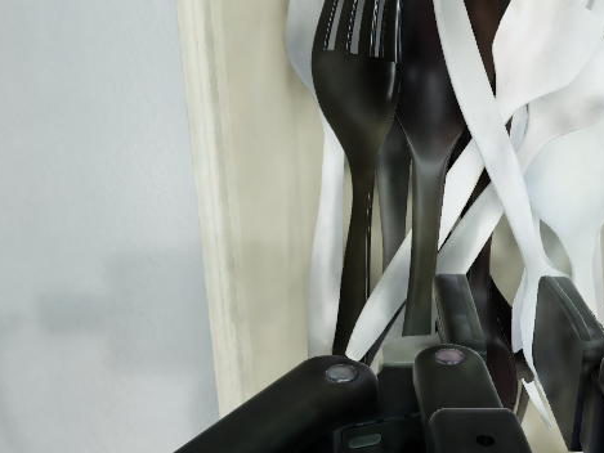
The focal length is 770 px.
Taken left-right from the claw, the cutlery at 374,83 is located 3 cm left.
Aligning the claw with the white plastic utensil at 465,79 in the gripper's frame takes 0 cm left and 4 cm up.
Relative to the jaws and in their own frame, point 384,336 is 2 cm left, 4 cm down and 8 cm forward.
Compared with the fingertips, point 334,107 sits off to the side by 4 cm left.
Moving straight along its axis, the tool tip reaches the level of the cutlery at 374,83 after 6 cm.
For the arm to point straight at the cutlery at 374,83, its up/down shift in the gripper's own frame is 4 cm up.
